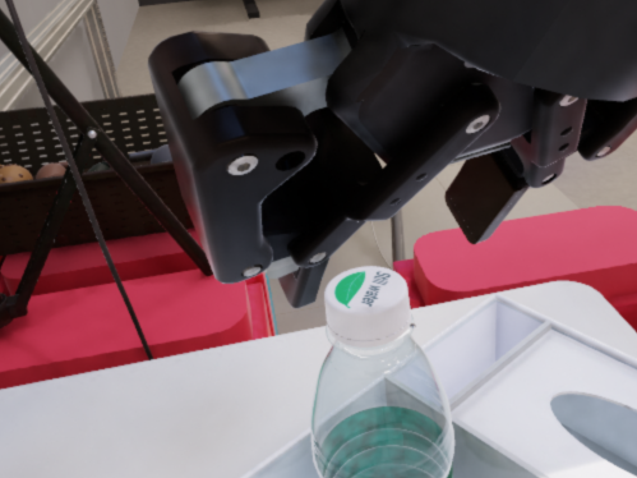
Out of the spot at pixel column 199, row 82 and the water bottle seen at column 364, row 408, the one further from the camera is the water bottle seen at column 364, row 408.
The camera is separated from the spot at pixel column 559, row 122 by 0.15 meters.
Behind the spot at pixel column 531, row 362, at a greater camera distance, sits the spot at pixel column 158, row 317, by 0.31 meters.
